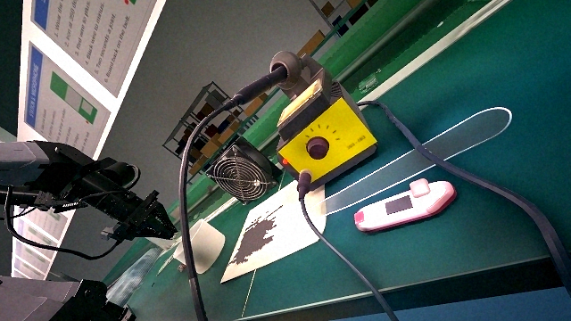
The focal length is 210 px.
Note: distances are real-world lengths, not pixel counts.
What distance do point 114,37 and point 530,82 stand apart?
60.5cm

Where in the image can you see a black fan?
(225, 173)

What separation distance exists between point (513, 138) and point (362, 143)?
0.124 m

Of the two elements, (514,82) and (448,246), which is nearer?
(448,246)

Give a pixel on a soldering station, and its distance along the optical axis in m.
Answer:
(332, 138), 0.259 m

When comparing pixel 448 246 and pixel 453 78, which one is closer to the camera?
pixel 448 246

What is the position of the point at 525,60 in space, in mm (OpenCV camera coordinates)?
(223, -93, 194)

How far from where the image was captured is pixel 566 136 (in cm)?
13.2

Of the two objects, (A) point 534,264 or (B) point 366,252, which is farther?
(B) point 366,252

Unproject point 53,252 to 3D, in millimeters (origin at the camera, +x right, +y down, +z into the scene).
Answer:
(-1245, 495, 1119)

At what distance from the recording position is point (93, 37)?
0.413 metres

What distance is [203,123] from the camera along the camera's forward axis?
0.166 m

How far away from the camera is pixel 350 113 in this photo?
241 mm

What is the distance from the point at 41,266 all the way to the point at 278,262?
1910mm

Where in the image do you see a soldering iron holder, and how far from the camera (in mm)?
(297, 85), 313 mm

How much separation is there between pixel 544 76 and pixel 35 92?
0.933 m

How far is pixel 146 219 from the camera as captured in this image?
0.422 metres

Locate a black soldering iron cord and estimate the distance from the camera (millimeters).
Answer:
[185, 167], 143 millimeters

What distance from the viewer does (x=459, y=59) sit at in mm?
270

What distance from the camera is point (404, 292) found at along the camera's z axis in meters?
0.147

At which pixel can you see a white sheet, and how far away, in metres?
(264,240), 0.322 metres

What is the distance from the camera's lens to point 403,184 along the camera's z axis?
0.201 metres
